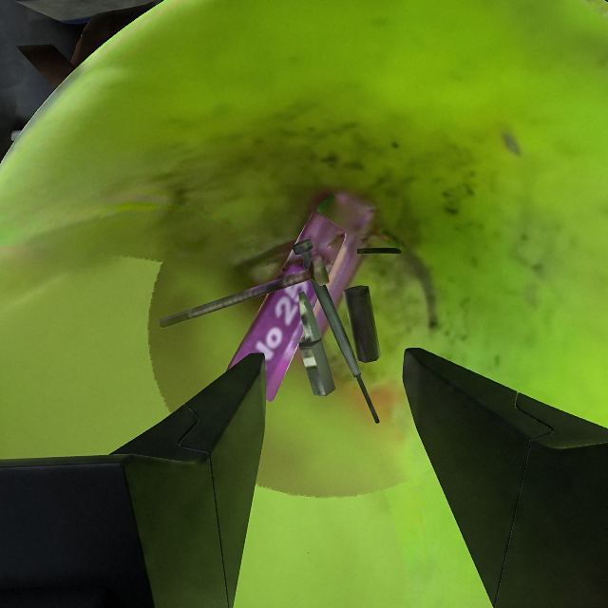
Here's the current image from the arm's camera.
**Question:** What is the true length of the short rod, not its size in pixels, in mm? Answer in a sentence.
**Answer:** The physical length of the short rod comes to roughly 29 mm.

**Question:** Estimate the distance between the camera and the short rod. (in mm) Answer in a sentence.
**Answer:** The z-distance from the camera to the short rod is 149 mm.

